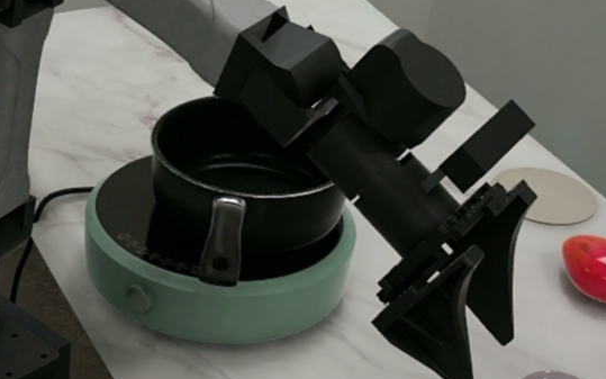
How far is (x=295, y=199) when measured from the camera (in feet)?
4.653

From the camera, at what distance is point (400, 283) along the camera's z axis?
110.3 centimetres

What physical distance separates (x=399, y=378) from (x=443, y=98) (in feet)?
1.501

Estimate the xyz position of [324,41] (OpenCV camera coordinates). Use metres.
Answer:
(0.016, -0.108, 1.119)

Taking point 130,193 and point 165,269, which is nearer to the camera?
point 165,269

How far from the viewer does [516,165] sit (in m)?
1.815

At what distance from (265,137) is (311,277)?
0.206m

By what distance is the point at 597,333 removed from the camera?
5.043 feet

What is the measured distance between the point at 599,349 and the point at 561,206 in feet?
0.869

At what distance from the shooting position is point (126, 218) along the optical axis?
1.485 meters

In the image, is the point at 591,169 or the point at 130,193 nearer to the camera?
the point at 130,193

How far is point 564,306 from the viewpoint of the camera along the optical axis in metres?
1.572

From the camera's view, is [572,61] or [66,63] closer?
[66,63]

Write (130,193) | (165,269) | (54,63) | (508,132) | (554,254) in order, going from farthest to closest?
(54,63) > (554,254) > (130,193) > (165,269) > (508,132)

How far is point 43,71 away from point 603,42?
1304 mm

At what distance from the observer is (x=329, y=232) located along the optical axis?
1.507 metres

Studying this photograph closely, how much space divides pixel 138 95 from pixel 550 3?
51.60 inches

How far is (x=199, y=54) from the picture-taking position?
3.644 feet

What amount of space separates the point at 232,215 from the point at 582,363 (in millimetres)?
391

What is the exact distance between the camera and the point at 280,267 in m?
1.444

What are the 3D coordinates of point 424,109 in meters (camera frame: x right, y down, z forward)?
(0.082, -0.054, 1.041)

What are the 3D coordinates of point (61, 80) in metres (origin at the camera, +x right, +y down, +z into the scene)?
(-0.294, -0.132, 1.865)

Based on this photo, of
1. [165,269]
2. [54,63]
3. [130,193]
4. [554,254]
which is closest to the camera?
[165,269]
